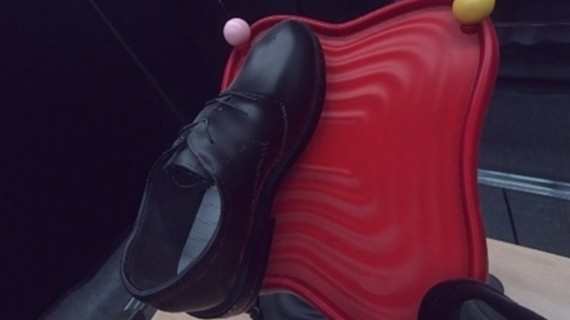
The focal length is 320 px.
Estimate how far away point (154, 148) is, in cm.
168.5
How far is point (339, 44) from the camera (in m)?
0.334
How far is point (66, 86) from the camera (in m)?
1.338
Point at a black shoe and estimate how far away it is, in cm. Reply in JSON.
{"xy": [195, 251], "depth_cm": 27.2}
